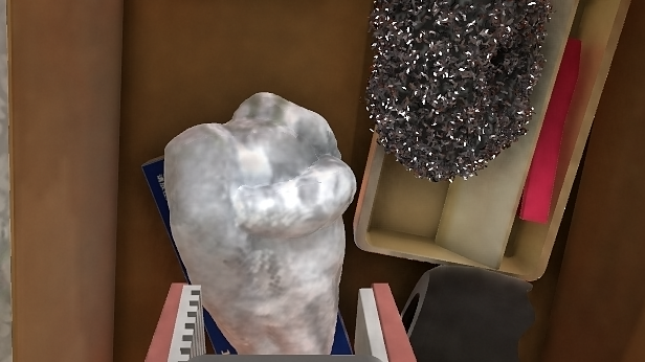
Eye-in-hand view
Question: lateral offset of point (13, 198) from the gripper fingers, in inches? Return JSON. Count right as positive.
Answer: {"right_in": -2.5}

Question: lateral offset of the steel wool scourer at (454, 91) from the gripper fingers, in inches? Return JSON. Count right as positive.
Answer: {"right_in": 2.0}

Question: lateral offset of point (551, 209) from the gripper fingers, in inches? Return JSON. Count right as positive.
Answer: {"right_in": 3.9}

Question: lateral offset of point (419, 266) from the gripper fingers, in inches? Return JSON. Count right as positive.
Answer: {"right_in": 2.3}

